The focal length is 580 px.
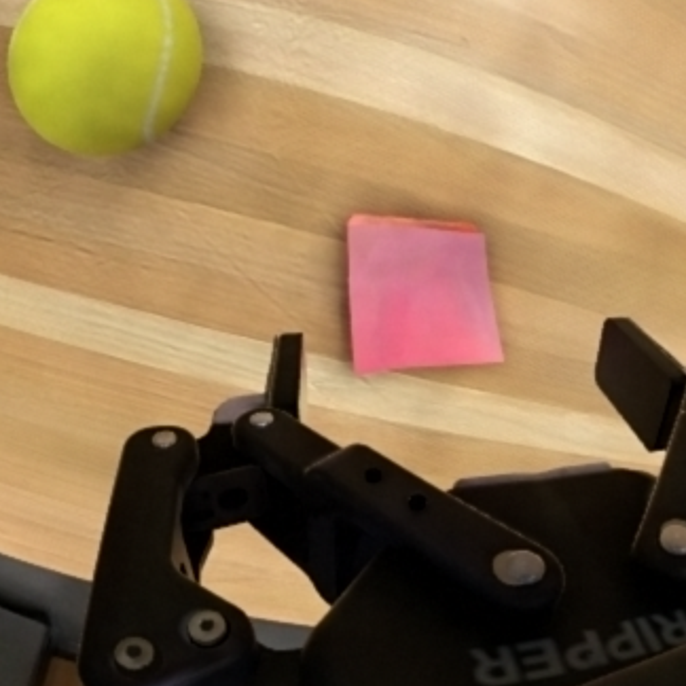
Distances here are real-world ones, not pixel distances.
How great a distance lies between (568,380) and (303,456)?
20.2cm

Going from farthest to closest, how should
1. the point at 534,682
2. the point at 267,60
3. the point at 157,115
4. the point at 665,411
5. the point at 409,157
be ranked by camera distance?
the point at 409,157
the point at 267,60
the point at 157,115
the point at 665,411
the point at 534,682

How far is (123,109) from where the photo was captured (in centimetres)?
14.5

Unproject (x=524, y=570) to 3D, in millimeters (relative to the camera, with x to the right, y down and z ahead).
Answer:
(24, 30, 70)

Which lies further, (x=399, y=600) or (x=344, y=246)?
(x=344, y=246)

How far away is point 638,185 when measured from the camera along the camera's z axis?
0.718ft

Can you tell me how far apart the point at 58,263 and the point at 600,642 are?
0.23 metres

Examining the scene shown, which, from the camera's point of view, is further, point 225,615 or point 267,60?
point 267,60

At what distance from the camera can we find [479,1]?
18.1 cm

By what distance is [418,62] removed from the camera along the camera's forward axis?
0.19 metres

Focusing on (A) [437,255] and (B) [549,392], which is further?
(B) [549,392]

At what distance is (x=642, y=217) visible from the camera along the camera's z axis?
0.742 ft

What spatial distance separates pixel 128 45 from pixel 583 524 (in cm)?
15.3

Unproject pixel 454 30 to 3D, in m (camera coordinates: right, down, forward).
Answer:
(0.041, -0.112, 0.187)

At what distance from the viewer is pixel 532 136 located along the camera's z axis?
208 mm

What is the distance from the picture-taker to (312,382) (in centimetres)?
25.7

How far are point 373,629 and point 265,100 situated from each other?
180 millimetres

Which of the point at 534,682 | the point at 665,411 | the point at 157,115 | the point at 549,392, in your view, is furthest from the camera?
the point at 549,392

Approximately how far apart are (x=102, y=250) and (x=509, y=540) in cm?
20.0

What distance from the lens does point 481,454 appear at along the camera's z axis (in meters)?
0.28

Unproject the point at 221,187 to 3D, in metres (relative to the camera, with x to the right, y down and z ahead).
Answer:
(-0.046, -0.059, 0.212)

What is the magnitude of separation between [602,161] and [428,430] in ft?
0.48

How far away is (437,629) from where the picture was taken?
70 mm
